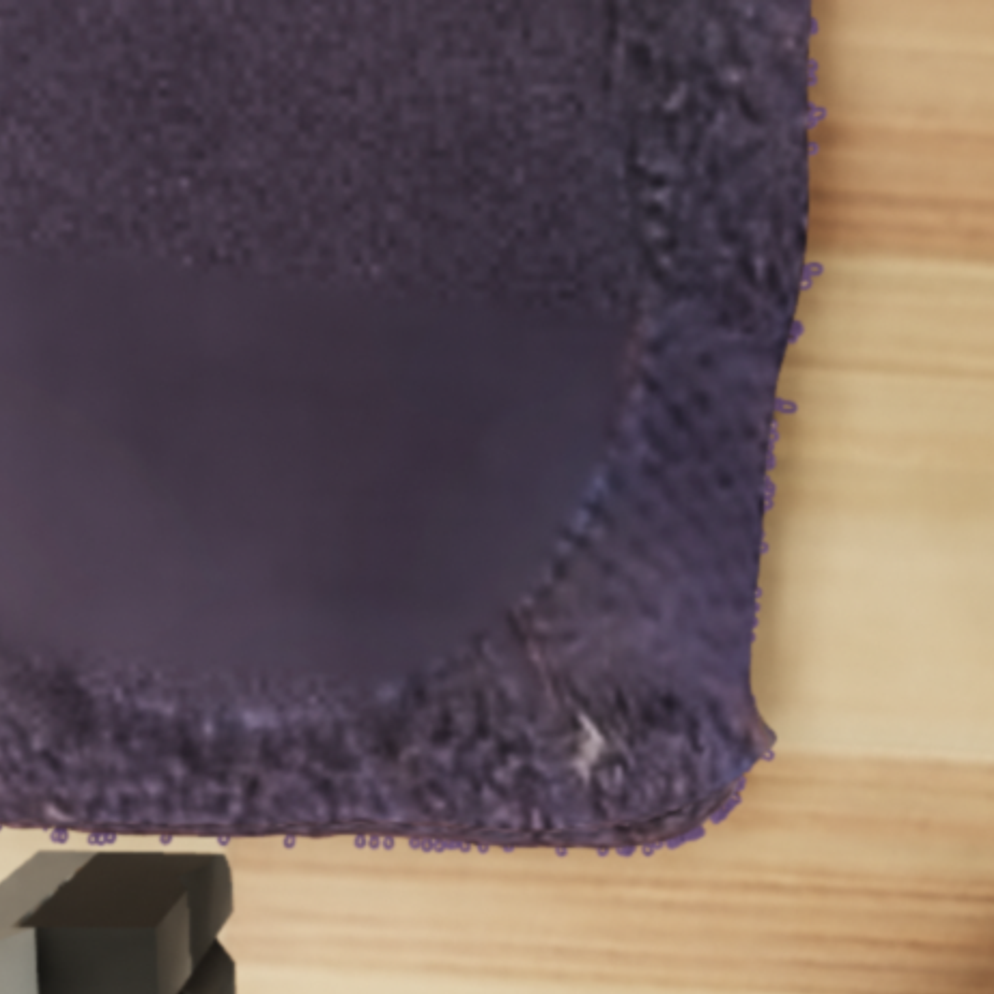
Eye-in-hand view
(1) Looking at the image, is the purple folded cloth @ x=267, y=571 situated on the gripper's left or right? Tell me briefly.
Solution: Should be left.
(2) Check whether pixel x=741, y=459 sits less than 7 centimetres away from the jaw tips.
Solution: yes
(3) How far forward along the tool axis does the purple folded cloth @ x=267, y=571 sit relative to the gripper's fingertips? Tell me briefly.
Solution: 3.3 centimetres more.
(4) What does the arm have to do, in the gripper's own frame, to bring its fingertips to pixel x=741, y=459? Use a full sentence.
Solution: Go 1.0 centimetres to the right, 3.8 centimetres up and 3.3 centimetres forward.
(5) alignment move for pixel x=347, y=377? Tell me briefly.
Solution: 3.2 centimetres to the left and 4.7 centimetres up, roughly.
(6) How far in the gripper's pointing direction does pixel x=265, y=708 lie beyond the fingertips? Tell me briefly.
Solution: Approx. 3.4 centimetres.
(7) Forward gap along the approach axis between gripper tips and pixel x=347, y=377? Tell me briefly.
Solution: Still 3.2 centimetres.
